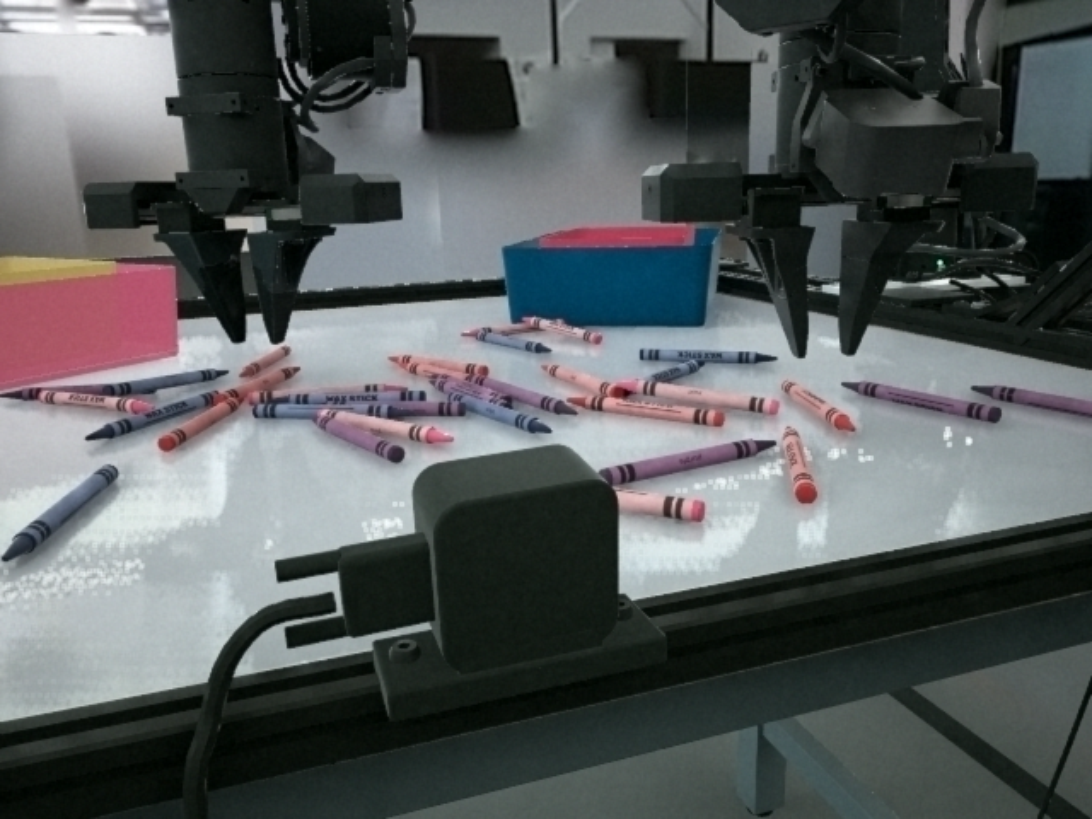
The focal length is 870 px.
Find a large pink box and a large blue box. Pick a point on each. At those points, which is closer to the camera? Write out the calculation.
Large pink box: at (50, 335), depth ≈ 59.4 cm
Large blue box: at (618, 278), depth ≈ 73.5 cm
Comparison: 59.4 < 73.5
Closer to the camera: large pink box
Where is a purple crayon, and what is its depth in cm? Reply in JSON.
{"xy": [439, 406], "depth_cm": 47.4}
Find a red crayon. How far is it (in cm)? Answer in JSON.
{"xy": [835, 418], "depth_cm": 42.9}
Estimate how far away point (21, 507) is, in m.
0.358
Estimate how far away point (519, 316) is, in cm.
76.6
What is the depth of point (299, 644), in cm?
20.6
